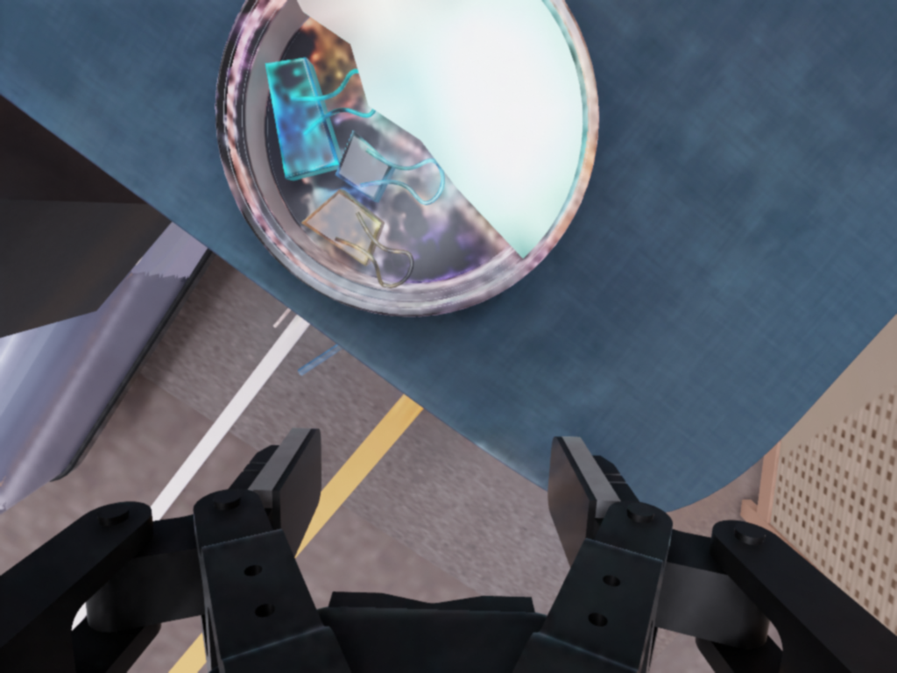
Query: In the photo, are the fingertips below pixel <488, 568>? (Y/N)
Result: N
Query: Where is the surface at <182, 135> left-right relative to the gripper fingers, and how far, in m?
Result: 0.089 m left
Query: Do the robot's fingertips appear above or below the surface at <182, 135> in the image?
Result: below
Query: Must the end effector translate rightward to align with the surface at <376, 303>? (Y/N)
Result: N
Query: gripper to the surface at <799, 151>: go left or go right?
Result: right
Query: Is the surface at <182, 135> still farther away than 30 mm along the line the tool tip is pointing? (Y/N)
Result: Y
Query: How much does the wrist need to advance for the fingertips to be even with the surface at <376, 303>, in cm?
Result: 1.7 cm
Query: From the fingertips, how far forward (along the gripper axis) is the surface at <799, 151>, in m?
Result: 0.066 m
